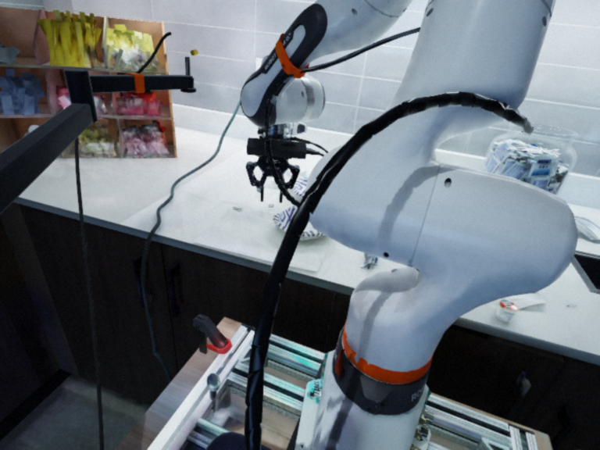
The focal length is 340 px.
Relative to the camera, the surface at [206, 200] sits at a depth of 0.94 meters.
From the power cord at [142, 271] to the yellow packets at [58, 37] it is 0.75 meters.
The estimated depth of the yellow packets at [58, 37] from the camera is 0.97 meters.
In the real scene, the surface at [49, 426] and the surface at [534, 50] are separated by 1.66 meters, point to point.
